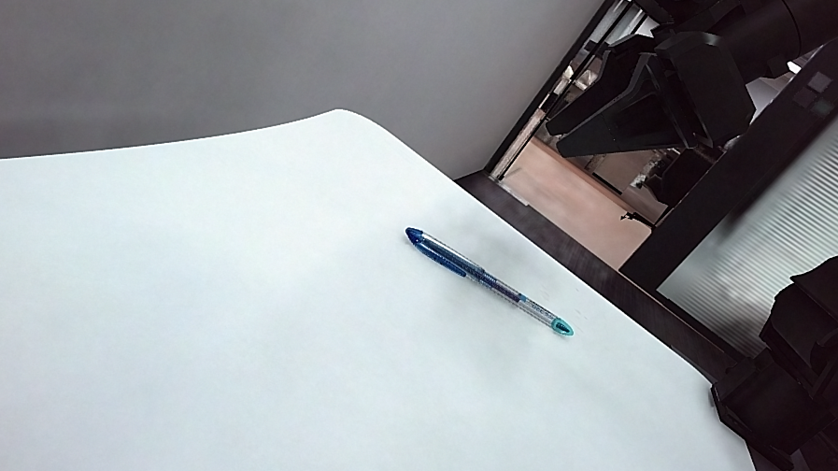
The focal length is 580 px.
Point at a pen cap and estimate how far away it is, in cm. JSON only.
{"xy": [434, 248], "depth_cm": 40.8}
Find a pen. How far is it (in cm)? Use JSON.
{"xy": [504, 289], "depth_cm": 41.8}
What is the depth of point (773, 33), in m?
0.352
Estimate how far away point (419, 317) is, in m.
0.335
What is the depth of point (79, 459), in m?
0.163
